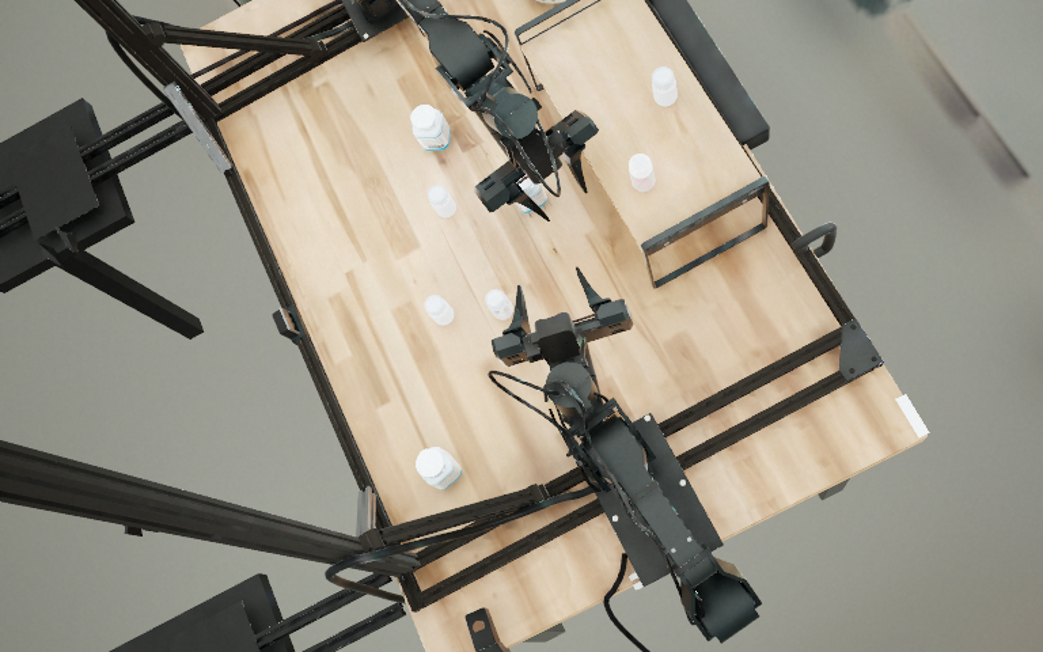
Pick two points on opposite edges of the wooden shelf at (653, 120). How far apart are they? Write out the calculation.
Actual size ≈ 19.6 cm
Edge pixels: (587, 160), (704, 91)
Apparent size = √((704 − 587)² + (160 − 91)²) = 136 px
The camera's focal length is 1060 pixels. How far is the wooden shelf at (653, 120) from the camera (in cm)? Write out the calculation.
Depth = focal length × actual size / apparent size = 1060 × 19.6 / 136 = 152.8 cm
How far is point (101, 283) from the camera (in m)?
2.219
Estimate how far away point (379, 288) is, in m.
1.714
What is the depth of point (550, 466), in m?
1.575
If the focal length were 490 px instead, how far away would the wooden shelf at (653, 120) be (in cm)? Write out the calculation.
Depth = focal length × actual size / apparent size = 490 × 19.6 / 136 = 70.6 cm
